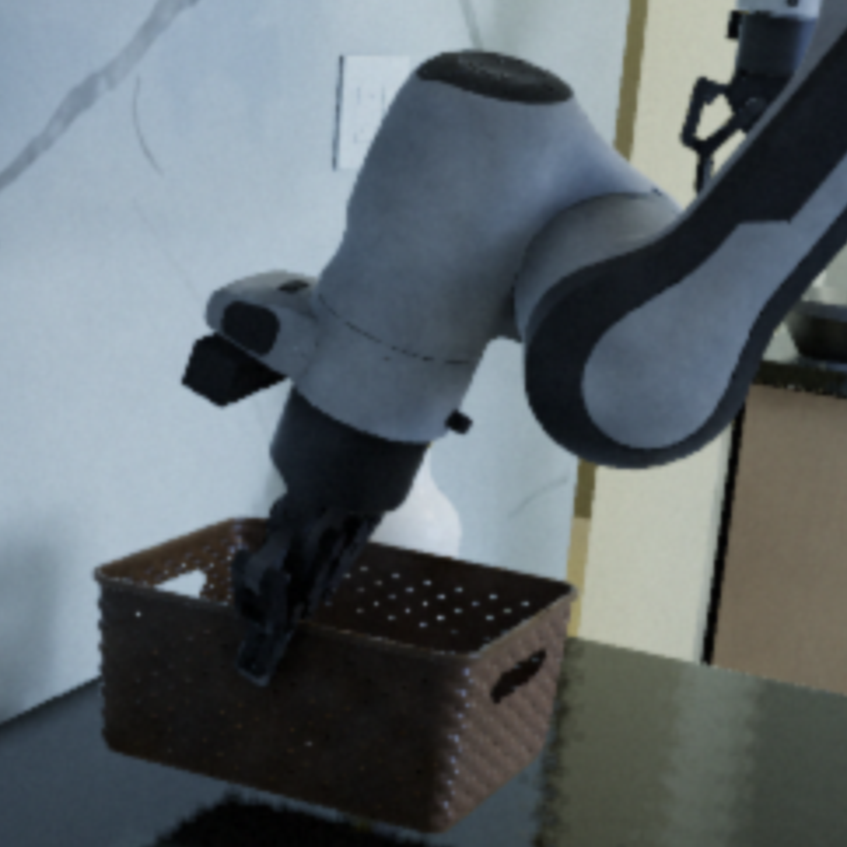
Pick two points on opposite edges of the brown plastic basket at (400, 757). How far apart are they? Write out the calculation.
Real span ≈ 26.5 cm
Edge pixels: (98, 624), (549, 718)
Span in pixels = √((549 − 98)² + (718 − 624)²) = 461 px
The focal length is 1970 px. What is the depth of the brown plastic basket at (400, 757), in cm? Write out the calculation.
Distance from the camera = focal length × real span / span in pixels = 1970 × 26.5 / 461 = 113.2 cm
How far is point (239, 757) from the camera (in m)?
1.08
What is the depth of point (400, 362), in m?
0.92
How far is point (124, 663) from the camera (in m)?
1.09
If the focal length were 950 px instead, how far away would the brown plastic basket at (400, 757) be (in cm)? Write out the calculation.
Distance from the camera = focal length × real span / span in pixels = 950 × 26.5 / 461 = 54.6 cm
